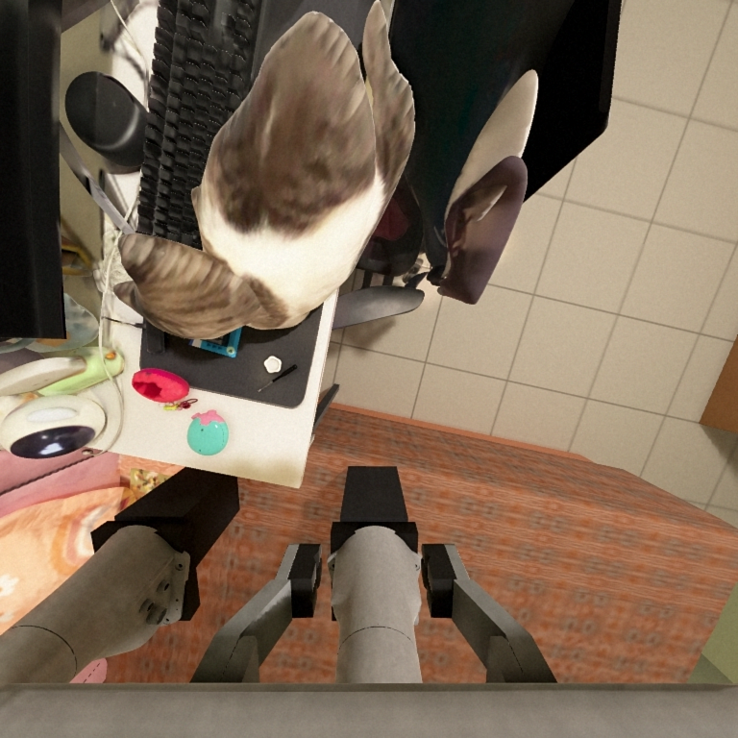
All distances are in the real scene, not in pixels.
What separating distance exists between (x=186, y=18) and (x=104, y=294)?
1.350ft

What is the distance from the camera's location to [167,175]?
0.330 meters

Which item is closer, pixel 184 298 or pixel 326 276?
pixel 184 298

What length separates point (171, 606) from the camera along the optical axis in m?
0.437

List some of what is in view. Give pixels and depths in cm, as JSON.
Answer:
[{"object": "white rounded gadget", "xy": [36, 426], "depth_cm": 32.7}, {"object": "black rounded bar", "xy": [156, 335], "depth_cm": 38.0}, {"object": "black round speaker", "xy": [104, 119], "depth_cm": 31.0}, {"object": "dark grey desk mat", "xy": [294, 349], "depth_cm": 39.5}, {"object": "pale green rounded box", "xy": [78, 374], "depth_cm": 35.4}]

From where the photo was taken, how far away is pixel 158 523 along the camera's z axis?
1.442 ft

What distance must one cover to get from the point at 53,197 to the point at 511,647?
52.7 centimetres

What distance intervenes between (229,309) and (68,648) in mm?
502

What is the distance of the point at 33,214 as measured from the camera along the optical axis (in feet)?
0.787

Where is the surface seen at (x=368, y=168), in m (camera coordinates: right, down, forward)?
(-0.001, -0.271, 0.295)

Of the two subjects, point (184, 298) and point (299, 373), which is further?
point (299, 373)

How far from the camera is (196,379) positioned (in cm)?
40.1

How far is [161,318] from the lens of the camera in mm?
227

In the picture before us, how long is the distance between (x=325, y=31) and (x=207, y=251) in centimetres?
26.4

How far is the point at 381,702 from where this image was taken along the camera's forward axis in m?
0.050

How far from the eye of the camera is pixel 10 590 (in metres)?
0.388

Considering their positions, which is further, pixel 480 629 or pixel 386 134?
pixel 386 134

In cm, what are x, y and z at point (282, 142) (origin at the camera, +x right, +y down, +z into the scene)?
(-8.8, -23.1, 22.2)
